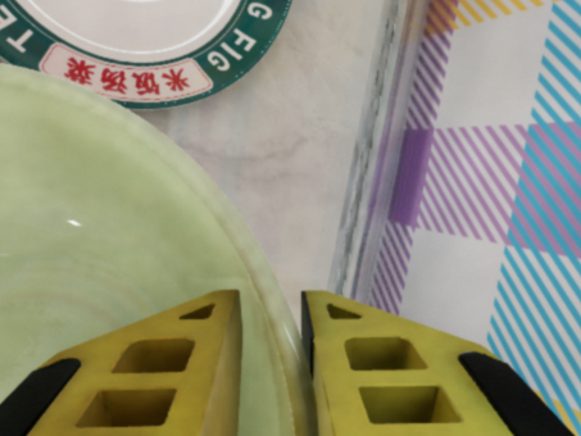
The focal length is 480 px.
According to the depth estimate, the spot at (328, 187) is 35.5 centimeters from the camera.
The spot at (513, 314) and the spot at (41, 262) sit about 30.3 centimeters from each other.
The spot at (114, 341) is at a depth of 7.4 centimeters.
